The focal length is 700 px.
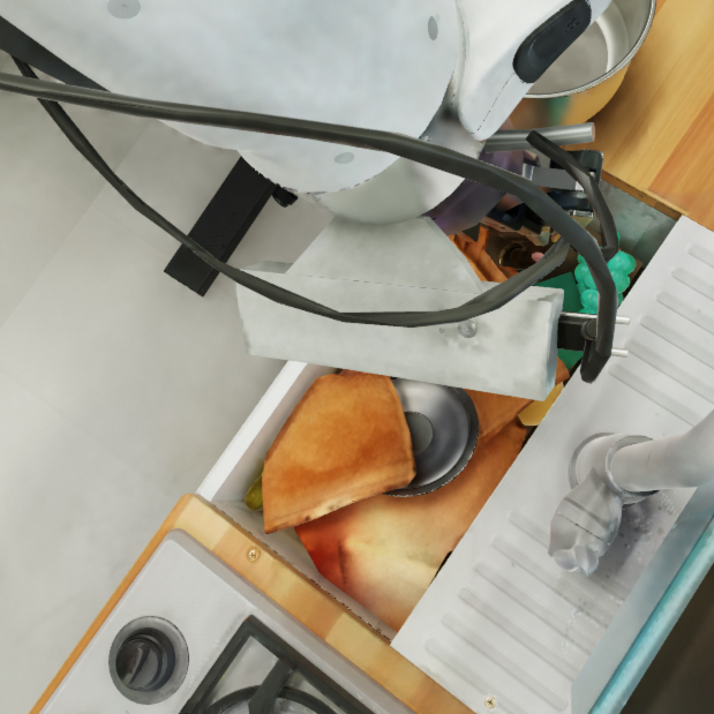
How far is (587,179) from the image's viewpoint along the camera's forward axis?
250 mm

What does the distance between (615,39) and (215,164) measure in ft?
2.626

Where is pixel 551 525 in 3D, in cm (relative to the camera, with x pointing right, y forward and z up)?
(10.4, 36.9, -9.0)

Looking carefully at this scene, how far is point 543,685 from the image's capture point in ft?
1.317

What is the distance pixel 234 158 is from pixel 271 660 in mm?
899

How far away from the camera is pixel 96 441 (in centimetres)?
109.3

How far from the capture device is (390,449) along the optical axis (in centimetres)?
46.1

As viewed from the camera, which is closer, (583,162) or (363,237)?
(363,237)

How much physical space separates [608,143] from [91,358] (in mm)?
894

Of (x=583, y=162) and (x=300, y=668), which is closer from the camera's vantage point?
(x=583, y=162)

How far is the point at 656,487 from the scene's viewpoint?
0.290 metres

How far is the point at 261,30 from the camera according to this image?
153mm

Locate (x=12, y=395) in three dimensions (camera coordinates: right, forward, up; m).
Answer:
(-0.545, 1.131, -0.061)

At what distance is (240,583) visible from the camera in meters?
0.435

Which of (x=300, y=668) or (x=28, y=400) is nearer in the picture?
(x=300, y=668)

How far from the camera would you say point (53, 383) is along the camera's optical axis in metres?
1.124

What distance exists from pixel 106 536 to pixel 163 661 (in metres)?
0.702
